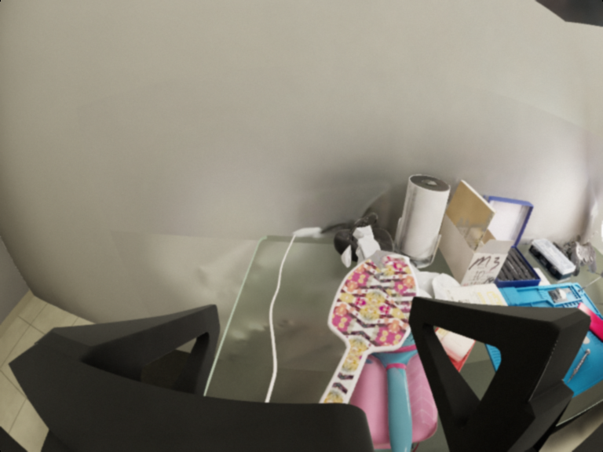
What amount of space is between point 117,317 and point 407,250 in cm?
137.6

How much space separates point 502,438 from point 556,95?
32.35 inches

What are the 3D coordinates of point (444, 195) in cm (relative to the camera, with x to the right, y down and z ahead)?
(29.1, -6.3, 47.3)

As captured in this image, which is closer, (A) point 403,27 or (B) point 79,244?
(A) point 403,27

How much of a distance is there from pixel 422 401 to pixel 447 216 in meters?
0.493

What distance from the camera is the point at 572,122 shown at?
1.323 feet

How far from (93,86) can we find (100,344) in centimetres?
82.2

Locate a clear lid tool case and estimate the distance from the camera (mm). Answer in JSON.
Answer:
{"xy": [544, 253], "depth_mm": 514}

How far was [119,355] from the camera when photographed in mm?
43

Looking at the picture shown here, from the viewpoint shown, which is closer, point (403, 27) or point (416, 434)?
point (416, 434)

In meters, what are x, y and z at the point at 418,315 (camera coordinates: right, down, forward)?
(0.051, 0.039, 0.101)

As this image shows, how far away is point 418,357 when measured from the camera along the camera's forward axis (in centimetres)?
26.2

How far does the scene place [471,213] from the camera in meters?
0.480

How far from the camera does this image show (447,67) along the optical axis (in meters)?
0.425

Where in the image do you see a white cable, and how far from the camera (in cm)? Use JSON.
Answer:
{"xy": [271, 308], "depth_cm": 46.2}

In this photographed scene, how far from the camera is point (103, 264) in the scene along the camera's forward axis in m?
0.851

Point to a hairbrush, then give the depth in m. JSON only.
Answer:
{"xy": [377, 291], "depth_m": 0.283}

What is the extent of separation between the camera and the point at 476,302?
40.4 cm

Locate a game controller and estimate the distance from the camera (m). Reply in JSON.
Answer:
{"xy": [586, 249], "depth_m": 0.461}

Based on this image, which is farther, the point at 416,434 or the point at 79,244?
the point at 79,244

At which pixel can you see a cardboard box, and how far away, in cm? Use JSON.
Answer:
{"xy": [460, 252], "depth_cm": 50.9}

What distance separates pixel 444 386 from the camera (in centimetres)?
7.3
